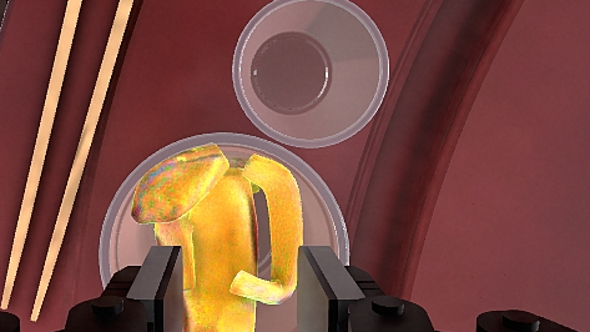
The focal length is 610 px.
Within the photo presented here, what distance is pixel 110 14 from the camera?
1.083 feet

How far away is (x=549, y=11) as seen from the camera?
0.322 meters

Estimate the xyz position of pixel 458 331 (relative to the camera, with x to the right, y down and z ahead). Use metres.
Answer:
(0.085, 0.087, 0.340)

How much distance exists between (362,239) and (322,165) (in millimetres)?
49

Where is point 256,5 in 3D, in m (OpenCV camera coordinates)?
(-0.022, -0.091, 0.339)

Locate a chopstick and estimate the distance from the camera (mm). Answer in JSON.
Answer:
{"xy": [18, 250], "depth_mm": 337}

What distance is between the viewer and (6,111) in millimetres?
331

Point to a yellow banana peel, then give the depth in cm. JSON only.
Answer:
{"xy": [201, 217], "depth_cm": 32.4}

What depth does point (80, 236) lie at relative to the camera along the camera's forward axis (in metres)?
0.346

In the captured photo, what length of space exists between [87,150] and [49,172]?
0.028 meters

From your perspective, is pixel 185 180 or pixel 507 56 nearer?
pixel 185 180

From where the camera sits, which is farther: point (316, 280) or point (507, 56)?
point (507, 56)

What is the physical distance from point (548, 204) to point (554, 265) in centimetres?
3.3

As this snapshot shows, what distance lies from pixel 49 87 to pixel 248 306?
16.4 centimetres

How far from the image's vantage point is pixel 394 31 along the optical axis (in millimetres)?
349

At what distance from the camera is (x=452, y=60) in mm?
355

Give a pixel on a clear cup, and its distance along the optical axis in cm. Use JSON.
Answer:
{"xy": [317, 94], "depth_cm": 34.7}

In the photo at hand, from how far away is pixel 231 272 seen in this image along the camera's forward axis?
0.337 m

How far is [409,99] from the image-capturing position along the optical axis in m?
0.356
